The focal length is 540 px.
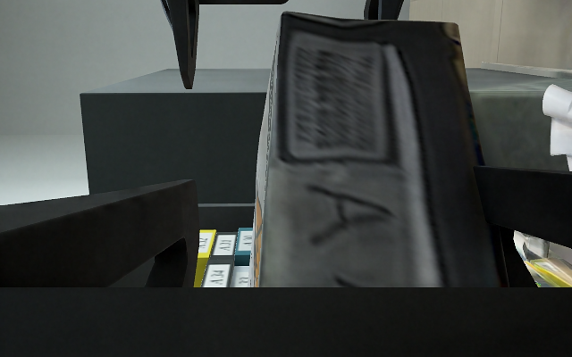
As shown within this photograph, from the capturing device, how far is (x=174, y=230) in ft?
0.298

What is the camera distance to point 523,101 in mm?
1024

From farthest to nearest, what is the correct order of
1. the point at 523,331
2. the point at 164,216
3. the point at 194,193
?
the point at 194,193, the point at 164,216, the point at 523,331

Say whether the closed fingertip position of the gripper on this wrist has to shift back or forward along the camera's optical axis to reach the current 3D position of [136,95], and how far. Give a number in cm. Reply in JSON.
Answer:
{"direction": "forward", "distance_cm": 88.6}

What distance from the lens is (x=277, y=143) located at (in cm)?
10.3

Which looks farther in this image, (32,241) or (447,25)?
(447,25)

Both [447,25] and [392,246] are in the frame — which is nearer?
[392,246]

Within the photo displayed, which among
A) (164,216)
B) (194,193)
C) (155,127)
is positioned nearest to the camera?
(164,216)

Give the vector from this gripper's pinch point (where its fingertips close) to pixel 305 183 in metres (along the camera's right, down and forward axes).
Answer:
(-0.005, -0.004, -0.015)

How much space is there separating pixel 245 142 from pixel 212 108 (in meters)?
0.089

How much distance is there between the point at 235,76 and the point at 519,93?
0.732m

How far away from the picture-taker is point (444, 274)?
0.091 metres

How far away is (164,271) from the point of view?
0.099 meters

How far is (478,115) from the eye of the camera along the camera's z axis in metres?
1.028

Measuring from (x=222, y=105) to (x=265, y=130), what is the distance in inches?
35.64

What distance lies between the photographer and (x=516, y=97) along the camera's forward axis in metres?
1.022

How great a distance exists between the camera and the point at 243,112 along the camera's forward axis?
101.4 centimetres

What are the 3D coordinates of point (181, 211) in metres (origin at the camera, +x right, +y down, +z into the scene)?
(-0.018, 0.006, 0.095)

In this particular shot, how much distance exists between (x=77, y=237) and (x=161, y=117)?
98.8 centimetres

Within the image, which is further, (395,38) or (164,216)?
(395,38)

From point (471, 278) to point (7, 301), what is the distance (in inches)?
3.04

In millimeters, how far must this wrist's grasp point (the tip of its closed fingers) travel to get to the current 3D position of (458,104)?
34

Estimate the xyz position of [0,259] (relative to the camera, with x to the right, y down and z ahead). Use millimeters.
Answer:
(-21, 6, 41)

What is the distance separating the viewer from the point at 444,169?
4.10 inches

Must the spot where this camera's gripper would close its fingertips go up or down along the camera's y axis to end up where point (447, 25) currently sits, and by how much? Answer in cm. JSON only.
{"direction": "up", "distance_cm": 4.0}

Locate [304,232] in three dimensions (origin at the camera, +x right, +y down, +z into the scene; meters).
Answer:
(0.003, 0.009, 0.093)
